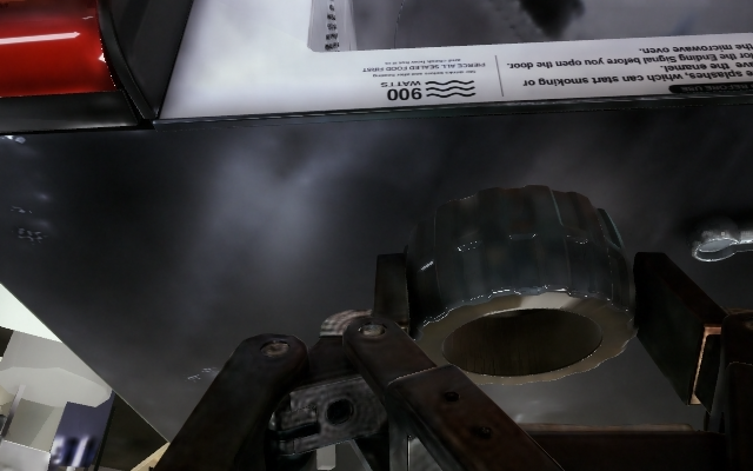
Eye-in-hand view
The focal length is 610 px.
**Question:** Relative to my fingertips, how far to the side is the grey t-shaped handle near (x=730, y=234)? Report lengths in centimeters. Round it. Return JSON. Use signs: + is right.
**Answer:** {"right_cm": 8}

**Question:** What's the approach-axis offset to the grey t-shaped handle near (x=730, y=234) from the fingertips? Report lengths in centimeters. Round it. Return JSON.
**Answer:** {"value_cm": 4}

